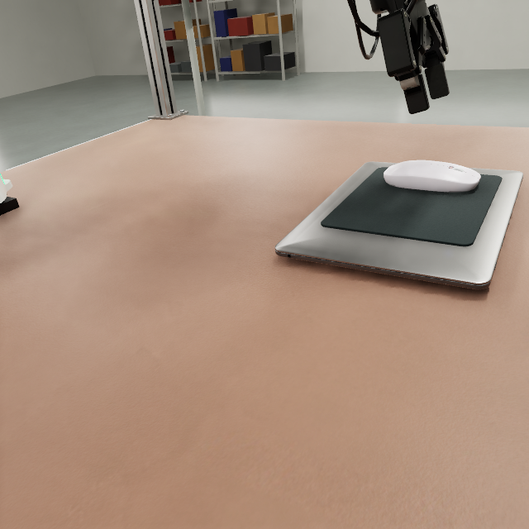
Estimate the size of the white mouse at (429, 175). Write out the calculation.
True size ≈ 11.4 cm
Endpoints: (384, 171), (479, 180)
Apparent size = √((479 − 384)² + (180 − 171)²) = 95 px
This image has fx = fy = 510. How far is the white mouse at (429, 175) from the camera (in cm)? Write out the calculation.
Distance = focal length × true size / apparent size = 510 × 11.4 / 95 = 61.2 cm
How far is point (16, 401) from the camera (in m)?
0.382
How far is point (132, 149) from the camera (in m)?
1.016
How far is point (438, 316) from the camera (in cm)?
42.5
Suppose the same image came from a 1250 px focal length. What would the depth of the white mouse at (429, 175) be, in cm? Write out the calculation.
Distance = focal length × true size / apparent size = 1250 × 11.4 / 95 = 150.0 cm
